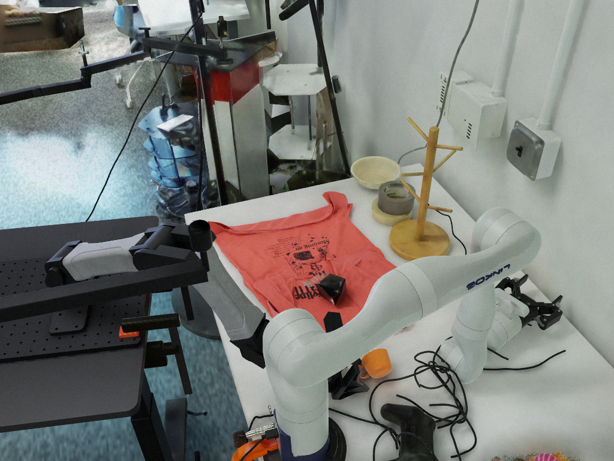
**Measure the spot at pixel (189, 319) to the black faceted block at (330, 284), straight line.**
0.41 m

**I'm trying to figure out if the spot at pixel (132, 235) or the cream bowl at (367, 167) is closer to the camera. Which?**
the spot at pixel (132, 235)

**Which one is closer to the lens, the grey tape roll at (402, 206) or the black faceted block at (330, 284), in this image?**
the black faceted block

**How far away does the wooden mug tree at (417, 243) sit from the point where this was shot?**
1.52 m

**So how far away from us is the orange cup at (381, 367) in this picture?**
1.17 m

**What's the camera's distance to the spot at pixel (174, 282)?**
0.65 m

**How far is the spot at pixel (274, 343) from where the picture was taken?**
0.86 m

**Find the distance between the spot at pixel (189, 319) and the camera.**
1.50 m

